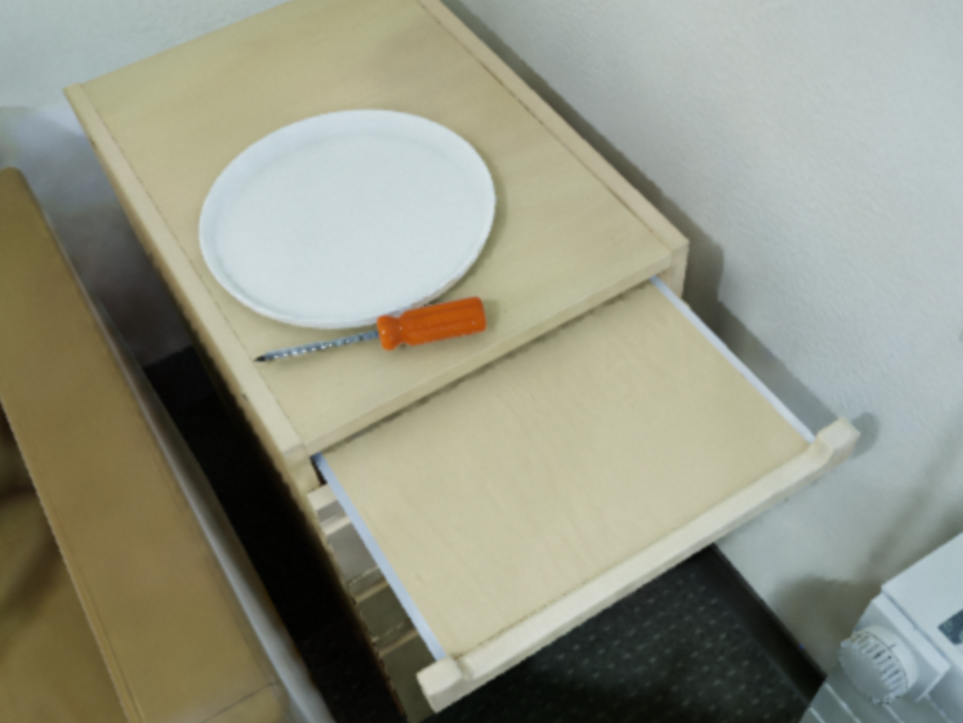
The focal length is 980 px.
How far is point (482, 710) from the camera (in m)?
1.378
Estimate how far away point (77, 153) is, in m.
1.279
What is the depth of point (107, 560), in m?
0.758
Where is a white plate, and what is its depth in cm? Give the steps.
Pixel: (314, 257)
Edges: (199, 219), (492, 219)
Apparent size = 492 - 199 = 293 px
Actual size: about 26.3 cm
Depth = focal length * actual size / apparent size = 980 * 26.3 / 293 = 88.0 cm
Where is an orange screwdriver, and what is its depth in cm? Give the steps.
Pixel: (436, 316)
Edges: (255, 358), (485, 312)
Apparent size = sqrt((485 - 255)^2 + (358 - 312)^2) = 235 px
Actual size: about 18.9 cm
Depth = focal length * actual size / apparent size = 980 * 18.9 / 235 = 78.8 cm
